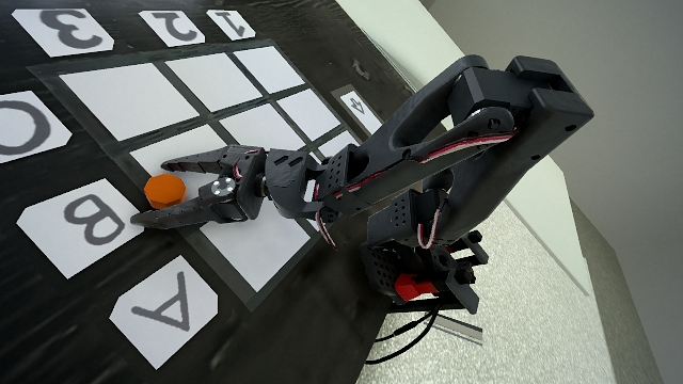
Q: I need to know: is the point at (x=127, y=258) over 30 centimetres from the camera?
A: no
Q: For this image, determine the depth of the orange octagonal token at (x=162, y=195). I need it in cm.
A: 21.0 centimetres
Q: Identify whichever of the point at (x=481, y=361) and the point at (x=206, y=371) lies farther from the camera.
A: the point at (x=481, y=361)
